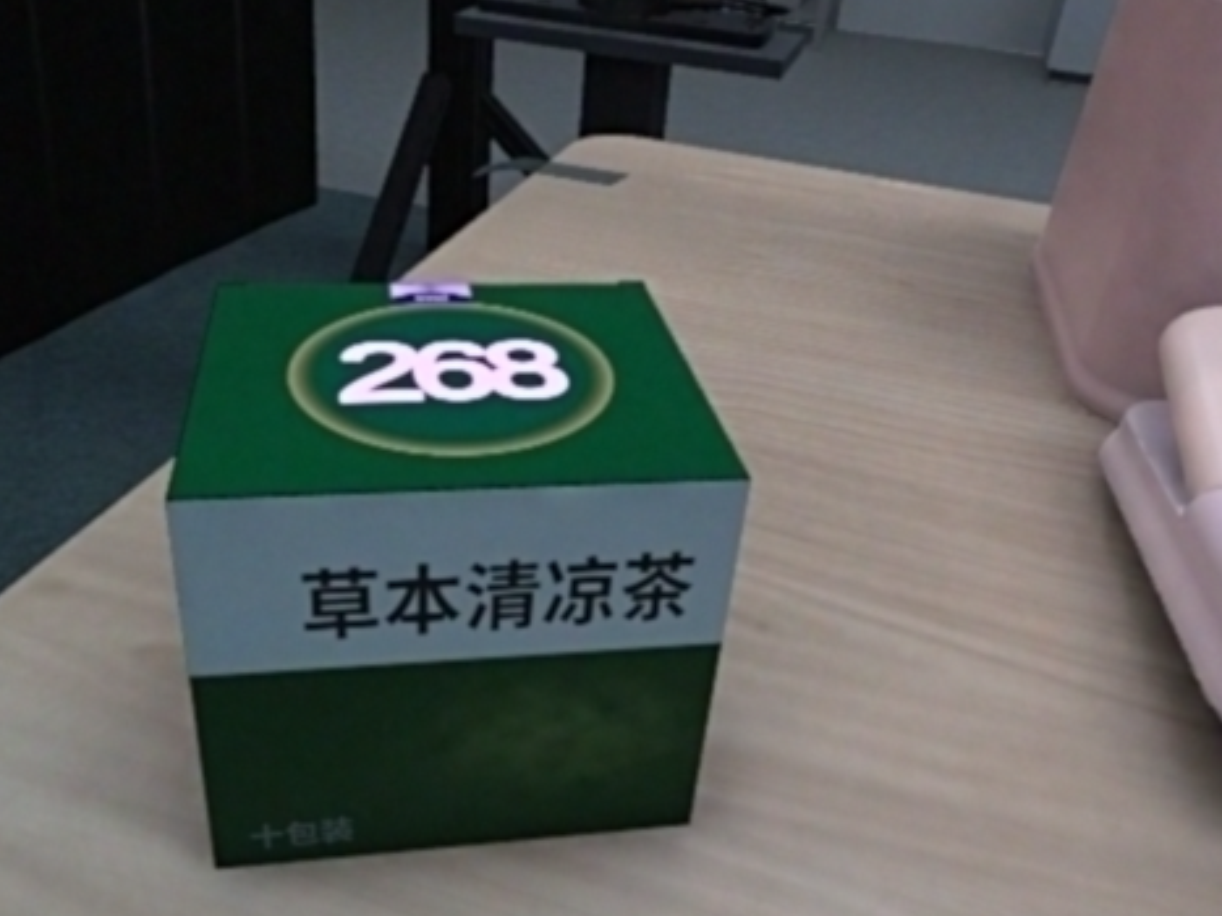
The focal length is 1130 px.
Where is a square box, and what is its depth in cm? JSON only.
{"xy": [375, 524], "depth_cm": 16.0}
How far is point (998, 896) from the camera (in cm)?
19.7
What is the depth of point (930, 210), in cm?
51.6
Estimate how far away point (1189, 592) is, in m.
0.240
